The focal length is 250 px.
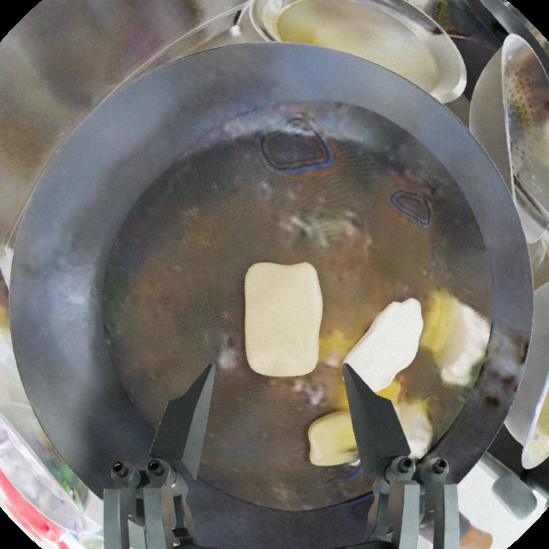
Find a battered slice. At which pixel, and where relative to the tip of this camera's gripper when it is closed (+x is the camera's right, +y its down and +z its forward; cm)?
(398, 319), offset (8.5, -1.5, 3.4)

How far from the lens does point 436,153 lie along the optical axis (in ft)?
0.45

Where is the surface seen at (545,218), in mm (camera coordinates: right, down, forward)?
(447, -92, 222)

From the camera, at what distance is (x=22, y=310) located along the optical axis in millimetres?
113

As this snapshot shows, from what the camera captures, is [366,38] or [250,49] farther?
[366,38]

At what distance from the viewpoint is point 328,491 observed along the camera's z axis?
0.500ft

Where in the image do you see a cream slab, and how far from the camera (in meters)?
[276, 324], 0.153 meters

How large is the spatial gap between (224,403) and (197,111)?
209 millimetres

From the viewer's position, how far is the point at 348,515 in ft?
0.43

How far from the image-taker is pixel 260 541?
121 mm

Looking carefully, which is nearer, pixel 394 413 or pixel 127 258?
pixel 394 413

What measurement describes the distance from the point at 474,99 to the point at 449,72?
82 millimetres

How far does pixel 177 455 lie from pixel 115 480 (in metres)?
0.03

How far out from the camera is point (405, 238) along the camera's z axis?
6.28 inches

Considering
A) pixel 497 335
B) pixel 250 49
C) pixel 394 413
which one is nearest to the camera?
pixel 394 413

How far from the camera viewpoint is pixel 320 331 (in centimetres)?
15.9

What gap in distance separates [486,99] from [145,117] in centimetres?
33.1

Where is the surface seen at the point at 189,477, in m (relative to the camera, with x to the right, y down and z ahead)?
(-0.032, 0.077, 0.068)

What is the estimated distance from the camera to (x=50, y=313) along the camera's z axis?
0.13 m
